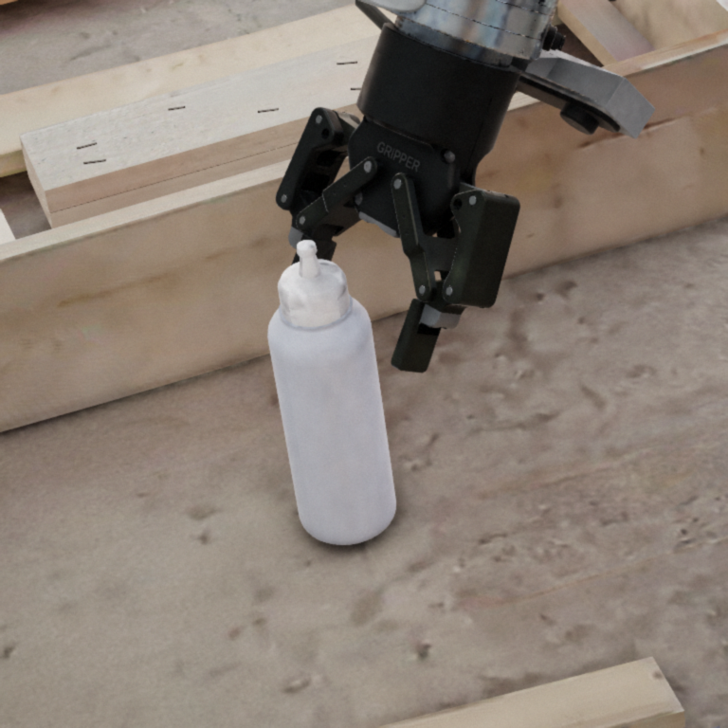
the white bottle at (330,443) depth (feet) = 4.0
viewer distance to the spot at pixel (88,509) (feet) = 4.3
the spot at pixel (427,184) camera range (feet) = 3.8
